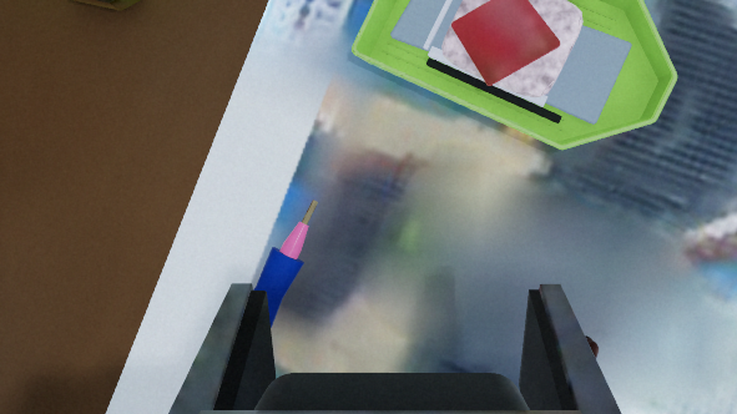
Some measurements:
What's the distance from my viewpoint to the red square?
=> 8.4 in
Is the spot at pixel [374, 334] beyond where the jaws end up after a 1.1 in advance along their pointing direction? (yes/no)
=> Yes
Checking: how far is the spot at pixel [341, 205] from my camera right now?
=> 9.1 in
In this image, how far are the gripper's fingertips from the spot at pixel [449, 86]?
=> 4.0 in
What planar nudge makes the fingers point straight at the red square?
=> 1.2 in right, 1.5 in up
Is the spot at pixel [341, 205] right of the gripper or left of it?
=> Left
Relative to my fingertips, how far to the side is the spot at pixel [374, 334]?
=> 0.3 in left
